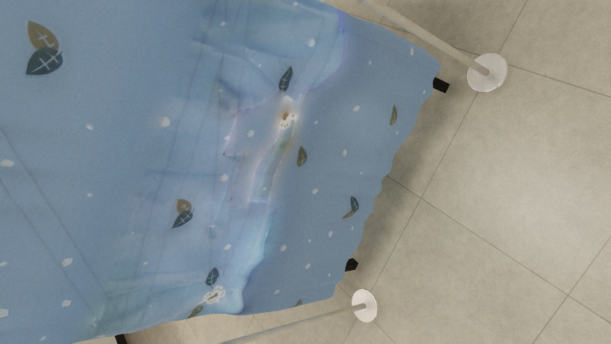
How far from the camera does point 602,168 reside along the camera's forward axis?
3.982 feet

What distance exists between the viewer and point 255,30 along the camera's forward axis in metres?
0.88

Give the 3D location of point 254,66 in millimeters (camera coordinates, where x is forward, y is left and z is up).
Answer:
(924, 119, 248)

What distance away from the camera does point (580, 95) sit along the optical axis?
126.7cm

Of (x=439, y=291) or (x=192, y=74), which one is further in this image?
(x=439, y=291)

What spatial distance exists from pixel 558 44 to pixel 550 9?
13.0cm

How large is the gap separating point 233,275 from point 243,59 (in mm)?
689

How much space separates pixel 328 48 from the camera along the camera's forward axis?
102.3 cm

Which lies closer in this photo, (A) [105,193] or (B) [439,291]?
(A) [105,193]

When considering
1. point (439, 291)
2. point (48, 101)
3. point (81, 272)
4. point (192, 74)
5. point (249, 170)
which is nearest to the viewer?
point (48, 101)

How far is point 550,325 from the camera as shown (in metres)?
1.29

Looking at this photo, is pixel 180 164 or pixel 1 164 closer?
pixel 1 164

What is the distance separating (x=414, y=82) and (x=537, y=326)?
0.91 m

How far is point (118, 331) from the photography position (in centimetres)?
106.3

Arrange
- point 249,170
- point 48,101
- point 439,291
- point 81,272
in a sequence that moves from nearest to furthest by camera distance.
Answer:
point 48,101
point 81,272
point 249,170
point 439,291

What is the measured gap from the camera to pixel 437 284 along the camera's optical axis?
5.153ft

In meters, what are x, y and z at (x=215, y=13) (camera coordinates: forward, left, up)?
(0.808, 0.184, 0.325)

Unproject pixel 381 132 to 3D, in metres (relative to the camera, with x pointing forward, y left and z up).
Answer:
(1.334, -0.258, 0.134)

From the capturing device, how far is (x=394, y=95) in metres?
1.28

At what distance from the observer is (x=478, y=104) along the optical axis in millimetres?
1500

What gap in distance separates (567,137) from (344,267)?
917mm

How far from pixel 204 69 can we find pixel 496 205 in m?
1.14

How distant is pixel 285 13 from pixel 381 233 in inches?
45.33
